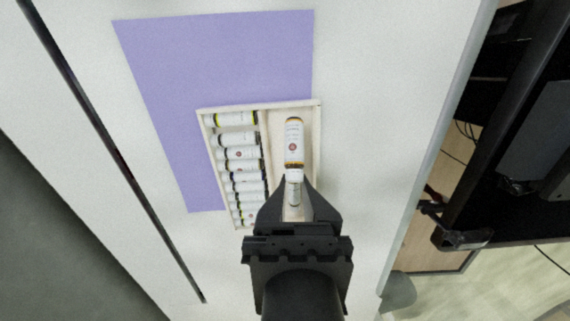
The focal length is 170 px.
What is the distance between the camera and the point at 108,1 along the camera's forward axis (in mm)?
203

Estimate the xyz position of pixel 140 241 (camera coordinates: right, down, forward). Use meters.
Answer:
(-0.357, 0.199, 0.408)

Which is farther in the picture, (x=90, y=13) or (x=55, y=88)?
(x=55, y=88)

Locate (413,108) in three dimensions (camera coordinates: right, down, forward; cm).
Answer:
(20.9, -8.5, 26.8)

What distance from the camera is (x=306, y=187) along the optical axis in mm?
173

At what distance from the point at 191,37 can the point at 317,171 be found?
0.870 ft

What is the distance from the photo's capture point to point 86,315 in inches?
15.57

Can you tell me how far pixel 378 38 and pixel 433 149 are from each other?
0.221 m

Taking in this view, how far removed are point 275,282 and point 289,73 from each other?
24.5cm

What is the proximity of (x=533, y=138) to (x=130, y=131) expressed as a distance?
0.623 meters

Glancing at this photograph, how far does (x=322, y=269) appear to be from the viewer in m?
0.119

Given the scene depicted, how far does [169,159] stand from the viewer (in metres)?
0.302

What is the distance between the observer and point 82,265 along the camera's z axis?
39.3cm

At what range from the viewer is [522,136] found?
250mm

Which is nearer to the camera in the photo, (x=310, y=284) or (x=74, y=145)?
(x=310, y=284)

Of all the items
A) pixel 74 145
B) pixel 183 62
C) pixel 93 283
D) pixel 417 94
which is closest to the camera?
pixel 183 62

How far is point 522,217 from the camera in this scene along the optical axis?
363 mm
